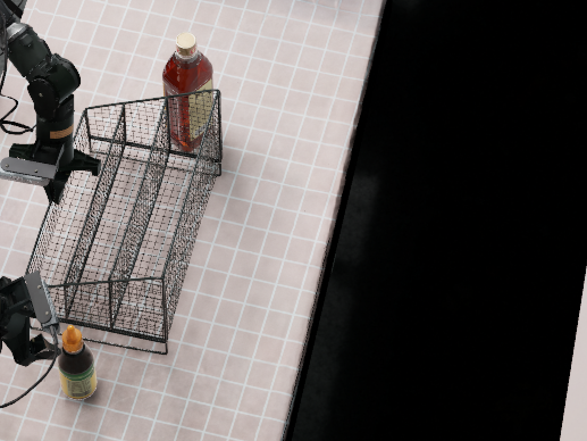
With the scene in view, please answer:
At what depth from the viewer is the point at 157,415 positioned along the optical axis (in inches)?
135.98

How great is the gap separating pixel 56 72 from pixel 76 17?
1.724 ft

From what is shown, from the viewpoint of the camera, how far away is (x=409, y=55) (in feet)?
15.653

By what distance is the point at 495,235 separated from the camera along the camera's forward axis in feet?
14.849

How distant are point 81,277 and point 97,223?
0.358ft

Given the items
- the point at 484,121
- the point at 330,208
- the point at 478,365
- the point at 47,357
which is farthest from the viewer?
the point at 484,121

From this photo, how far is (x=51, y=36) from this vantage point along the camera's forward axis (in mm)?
3848

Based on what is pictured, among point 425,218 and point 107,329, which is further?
point 425,218

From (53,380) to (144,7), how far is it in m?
0.745

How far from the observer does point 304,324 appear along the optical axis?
3.543 meters

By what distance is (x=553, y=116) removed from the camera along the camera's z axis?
4.688 metres

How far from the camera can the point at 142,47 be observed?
3.837 metres

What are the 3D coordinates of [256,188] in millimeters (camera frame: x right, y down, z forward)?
(-62, -53, 3683)

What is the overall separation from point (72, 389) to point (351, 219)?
1230mm

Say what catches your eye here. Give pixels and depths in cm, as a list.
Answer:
- black wire rack (110, 292): 338.6 cm
- small seasoning bottle (77, 387): 342.4 cm

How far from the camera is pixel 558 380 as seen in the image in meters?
4.348

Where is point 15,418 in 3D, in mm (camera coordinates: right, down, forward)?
(-428, 305, 3448)

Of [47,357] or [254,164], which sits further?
[254,164]
